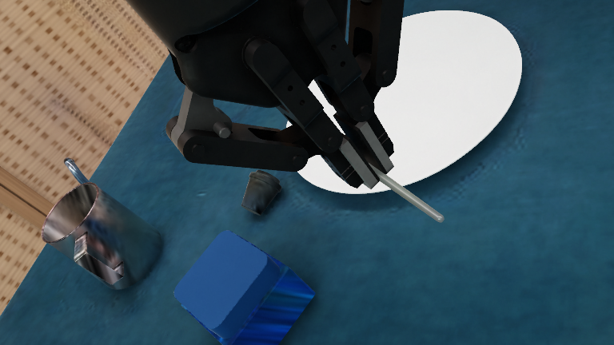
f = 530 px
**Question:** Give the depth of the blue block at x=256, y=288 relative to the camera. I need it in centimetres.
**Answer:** 34.6 cm

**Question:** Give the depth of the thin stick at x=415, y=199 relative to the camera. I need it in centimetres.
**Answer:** 25.1 cm

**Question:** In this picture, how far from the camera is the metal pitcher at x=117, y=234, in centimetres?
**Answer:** 46.4 cm

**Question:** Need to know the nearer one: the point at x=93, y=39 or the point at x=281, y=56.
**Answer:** The point at x=281, y=56

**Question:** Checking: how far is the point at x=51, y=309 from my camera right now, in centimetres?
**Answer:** 53.2 cm

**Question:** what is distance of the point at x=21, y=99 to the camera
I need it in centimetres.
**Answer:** 115.3 cm

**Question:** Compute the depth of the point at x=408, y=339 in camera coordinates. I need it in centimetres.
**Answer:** 32.5 cm

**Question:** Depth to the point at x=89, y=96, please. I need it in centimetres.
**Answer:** 124.0 cm

